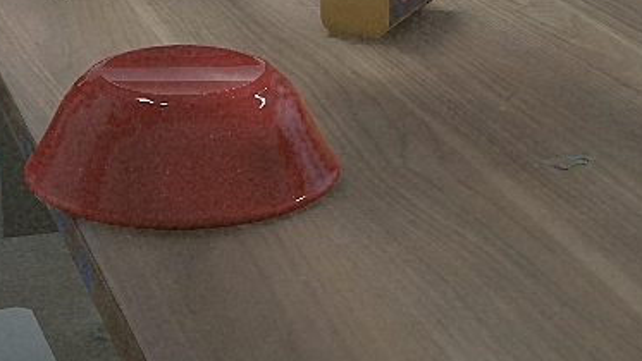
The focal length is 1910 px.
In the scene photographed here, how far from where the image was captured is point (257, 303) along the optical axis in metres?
0.83

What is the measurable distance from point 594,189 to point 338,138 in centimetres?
14.9

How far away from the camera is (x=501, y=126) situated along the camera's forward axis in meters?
1.06

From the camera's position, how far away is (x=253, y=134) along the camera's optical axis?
92.5cm

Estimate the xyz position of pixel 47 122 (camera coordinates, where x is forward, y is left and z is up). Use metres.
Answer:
(1.054, 0.152, 0.032)

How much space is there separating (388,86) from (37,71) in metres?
0.21

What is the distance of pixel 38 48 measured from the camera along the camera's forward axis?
1187 mm

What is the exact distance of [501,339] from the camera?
0.80 meters

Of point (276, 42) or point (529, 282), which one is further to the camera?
point (276, 42)

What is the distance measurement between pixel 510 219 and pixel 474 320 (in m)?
0.12

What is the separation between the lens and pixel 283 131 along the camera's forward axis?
36.92 inches

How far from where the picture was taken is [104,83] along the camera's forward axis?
3.091 feet

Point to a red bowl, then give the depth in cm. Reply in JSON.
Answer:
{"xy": [207, 117], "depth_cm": 91.8}

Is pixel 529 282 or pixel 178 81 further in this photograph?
pixel 178 81

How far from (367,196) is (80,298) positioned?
203.4cm

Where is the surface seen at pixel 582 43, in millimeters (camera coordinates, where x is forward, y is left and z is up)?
(1210, -166, 87)

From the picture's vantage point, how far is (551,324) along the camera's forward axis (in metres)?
0.82

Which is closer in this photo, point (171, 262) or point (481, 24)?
point (171, 262)
